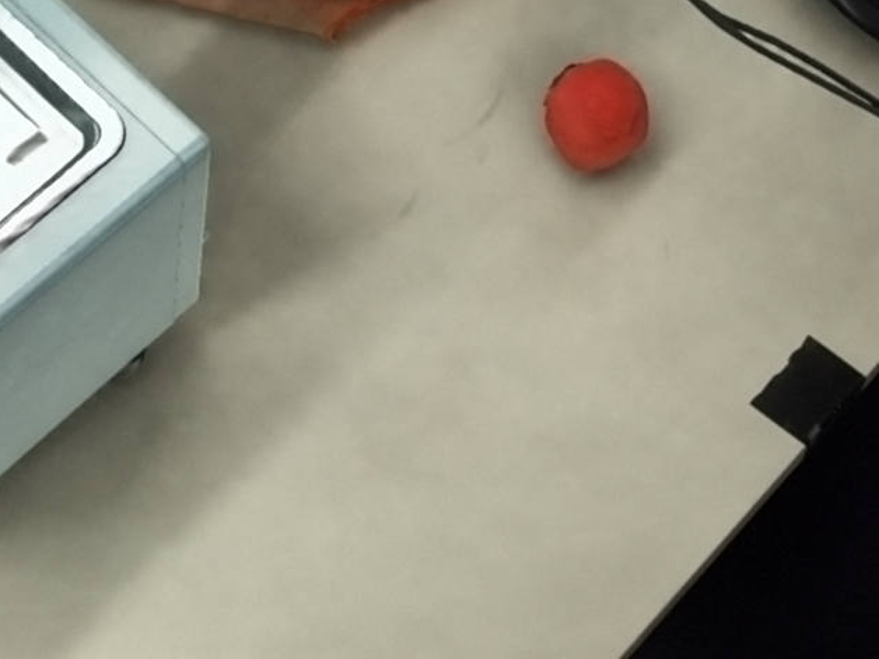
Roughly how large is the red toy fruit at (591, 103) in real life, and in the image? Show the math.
Real size ≈ 5.4 cm
Edges: (572, 64), (619, 159)
Apparent size = sqrt((619 - 572)^2 + (159 - 64)^2) = 106 px
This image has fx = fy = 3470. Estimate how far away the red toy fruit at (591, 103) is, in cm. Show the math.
Distance from the camera = focal length * real size / apparent size = 3470 * 5.4 / 106 = 176.8 cm
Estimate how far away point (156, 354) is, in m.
1.724
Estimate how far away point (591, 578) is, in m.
1.669
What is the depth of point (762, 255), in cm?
175.6
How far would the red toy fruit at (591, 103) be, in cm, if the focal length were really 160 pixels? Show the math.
Distance from the camera = focal length * real size / apparent size = 160 * 5.4 / 106 = 8.2 cm
